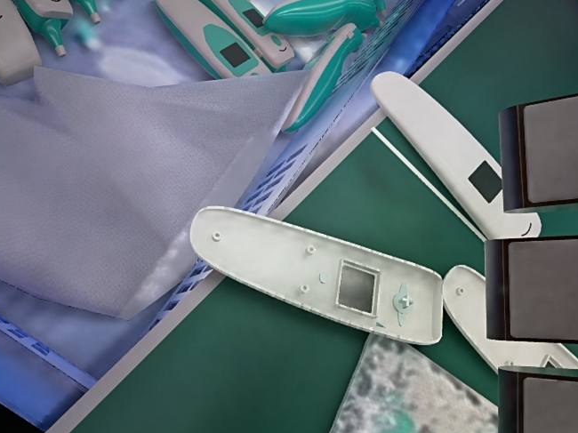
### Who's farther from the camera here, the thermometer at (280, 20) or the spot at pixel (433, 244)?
The thermometer at (280, 20).

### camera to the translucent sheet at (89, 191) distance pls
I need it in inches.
15.9 in.

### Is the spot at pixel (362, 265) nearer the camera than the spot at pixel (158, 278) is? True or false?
True.

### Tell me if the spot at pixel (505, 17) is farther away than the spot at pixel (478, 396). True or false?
True.

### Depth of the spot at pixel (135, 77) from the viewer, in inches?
18.7 in.

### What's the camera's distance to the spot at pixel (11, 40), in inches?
16.6 in.

